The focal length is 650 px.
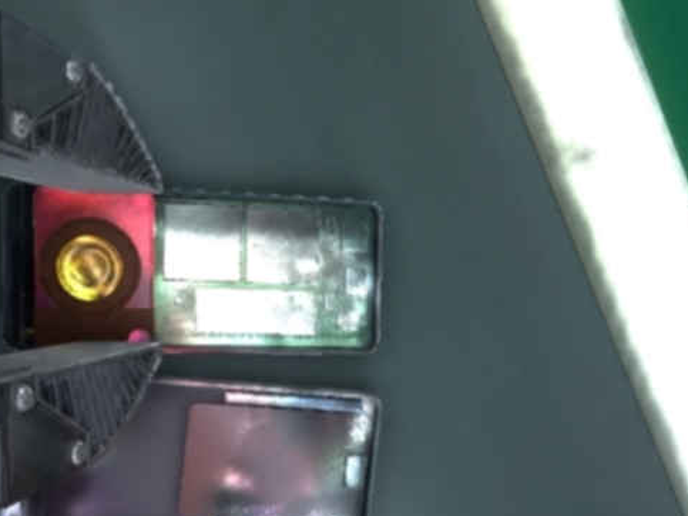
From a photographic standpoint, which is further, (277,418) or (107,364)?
(277,418)

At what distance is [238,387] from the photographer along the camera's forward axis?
20.2 cm

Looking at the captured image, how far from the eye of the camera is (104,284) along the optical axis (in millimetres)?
191

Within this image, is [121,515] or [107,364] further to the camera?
[121,515]

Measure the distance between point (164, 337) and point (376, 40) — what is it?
118 mm

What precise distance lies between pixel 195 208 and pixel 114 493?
3.61 inches

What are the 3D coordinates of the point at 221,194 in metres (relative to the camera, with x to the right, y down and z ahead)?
(-0.038, -0.019, 0.202)

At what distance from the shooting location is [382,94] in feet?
0.729

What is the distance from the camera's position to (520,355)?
0.754 feet

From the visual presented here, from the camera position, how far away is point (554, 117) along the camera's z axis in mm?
234

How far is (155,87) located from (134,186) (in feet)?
0.158

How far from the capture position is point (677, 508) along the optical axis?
0.791 feet

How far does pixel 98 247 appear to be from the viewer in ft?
0.626

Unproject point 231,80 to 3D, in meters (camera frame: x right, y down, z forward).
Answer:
(-0.036, -0.056, 0.212)

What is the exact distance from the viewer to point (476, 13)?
229mm

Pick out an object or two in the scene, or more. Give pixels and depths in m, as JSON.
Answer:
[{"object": "opened phone case", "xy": [274, 275], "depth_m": 0.206}]

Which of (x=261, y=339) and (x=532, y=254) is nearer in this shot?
(x=261, y=339)
